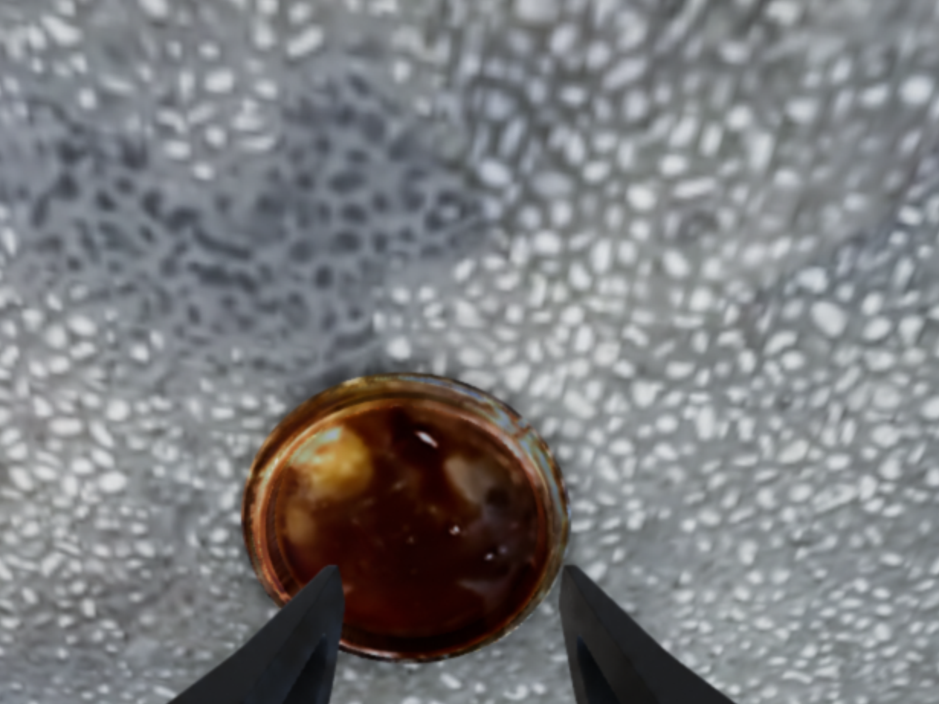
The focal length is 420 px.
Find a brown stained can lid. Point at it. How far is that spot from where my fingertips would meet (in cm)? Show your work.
Where the fingertips would meet: at (450, 584), depth: about 10.5 cm
Brown stained can lid: at (391, 512), depth: about 13.8 cm
Forward = object depth - fingertip depth = 13.8 - 10.5 = 3.3 cm
Right of the fingertips: about -1.8 cm
Down from the fingertips: about -1.0 cm
Total distance = sqrt(forward^2 + right^2 + down^2) = sqrt(3.3^2 + (-1.8)^2 + (-1.0)^2) = 3.9 cm
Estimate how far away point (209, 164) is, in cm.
11.2
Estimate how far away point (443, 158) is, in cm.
11.2
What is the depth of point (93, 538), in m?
0.143
